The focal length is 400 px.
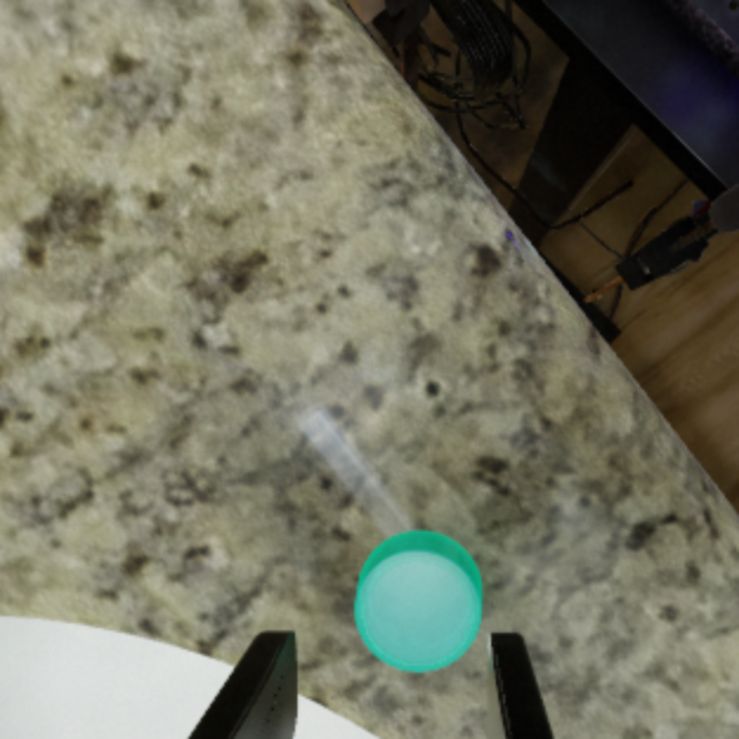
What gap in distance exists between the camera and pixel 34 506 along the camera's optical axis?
12.1 centimetres

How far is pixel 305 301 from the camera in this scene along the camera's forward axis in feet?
0.34

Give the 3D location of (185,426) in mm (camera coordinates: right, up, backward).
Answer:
(-43, -14, -111)

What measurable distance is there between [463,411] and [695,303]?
103.9 centimetres

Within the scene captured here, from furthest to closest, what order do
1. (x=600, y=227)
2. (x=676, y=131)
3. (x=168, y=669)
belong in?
(x=600, y=227), (x=168, y=669), (x=676, y=131)

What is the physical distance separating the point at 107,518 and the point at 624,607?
0.440 ft

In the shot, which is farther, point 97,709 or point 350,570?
point 97,709

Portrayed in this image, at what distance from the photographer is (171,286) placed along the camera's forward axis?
0.11 metres

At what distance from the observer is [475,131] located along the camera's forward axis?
0.90 metres

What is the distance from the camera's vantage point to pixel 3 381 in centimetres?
12.1

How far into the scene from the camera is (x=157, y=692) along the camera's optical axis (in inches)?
11.34

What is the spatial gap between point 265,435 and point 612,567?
0.09 metres

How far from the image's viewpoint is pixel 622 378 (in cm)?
9.0

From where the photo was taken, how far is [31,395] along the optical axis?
4.72 inches

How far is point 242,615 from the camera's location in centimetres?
11.0

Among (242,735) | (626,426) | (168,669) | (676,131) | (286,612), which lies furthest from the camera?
(168,669)

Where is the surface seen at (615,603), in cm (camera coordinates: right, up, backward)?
(6.3, -5.9, -8.9)

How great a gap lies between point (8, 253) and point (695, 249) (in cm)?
31.7

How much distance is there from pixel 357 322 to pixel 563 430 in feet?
0.19

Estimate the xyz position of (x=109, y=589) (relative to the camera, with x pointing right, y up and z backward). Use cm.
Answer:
(-6.4, -5.7, -11.7)

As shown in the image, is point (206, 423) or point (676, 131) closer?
point (206, 423)

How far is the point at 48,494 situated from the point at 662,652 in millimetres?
162

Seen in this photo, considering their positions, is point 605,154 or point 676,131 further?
point 605,154
